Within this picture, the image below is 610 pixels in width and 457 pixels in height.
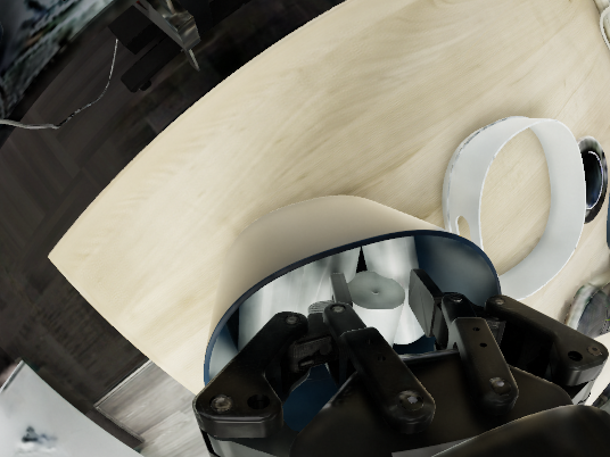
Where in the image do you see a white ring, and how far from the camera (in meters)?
[485,146], 0.179 meters

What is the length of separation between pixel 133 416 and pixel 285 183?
1.541 metres

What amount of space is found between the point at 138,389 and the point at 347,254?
139.5 cm

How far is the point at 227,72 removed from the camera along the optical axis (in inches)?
36.43

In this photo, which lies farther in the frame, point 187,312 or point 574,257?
point 574,257

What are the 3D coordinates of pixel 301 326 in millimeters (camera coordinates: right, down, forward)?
(-1, 35, 112)

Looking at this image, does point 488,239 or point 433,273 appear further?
point 488,239

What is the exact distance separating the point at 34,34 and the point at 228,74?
2.814 ft

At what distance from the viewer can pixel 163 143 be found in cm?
17.0

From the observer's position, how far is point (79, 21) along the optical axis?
0.153m

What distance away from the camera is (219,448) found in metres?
0.072

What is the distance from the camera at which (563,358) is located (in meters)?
0.075

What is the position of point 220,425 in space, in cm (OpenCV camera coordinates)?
(-2.1, 5.0, 6.9)

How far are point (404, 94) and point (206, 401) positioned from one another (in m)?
0.198

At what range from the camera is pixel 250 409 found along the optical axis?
0.236 ft

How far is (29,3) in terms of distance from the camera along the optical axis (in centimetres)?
13.6

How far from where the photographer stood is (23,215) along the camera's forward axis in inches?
34.60

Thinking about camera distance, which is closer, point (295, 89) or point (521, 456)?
point (521, 456)
